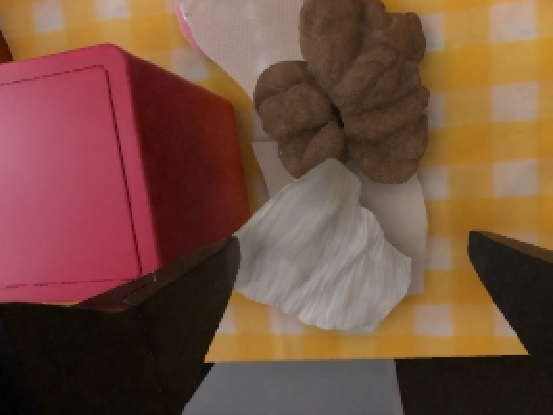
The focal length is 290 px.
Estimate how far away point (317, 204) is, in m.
0.172
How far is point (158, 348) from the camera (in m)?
0.064
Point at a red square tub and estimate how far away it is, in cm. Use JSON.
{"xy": [202, 189], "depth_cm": 17.2}
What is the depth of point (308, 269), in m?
0.192
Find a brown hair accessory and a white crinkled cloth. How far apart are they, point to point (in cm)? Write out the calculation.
Brown hair accessory: pixel (361, 70), depth ≈ 16.7 cm
White crinkled cloth: pixel (296, 262), depth ≈ 18.6 cm
Offset across the image ≈ 12.4 cm
Depth offset = 18.6 − 16.7 = 1.9 cm
Total distance = √(offset across the image² + depth offset²) = √(12.4² + 1.9²) = 12.5 cm
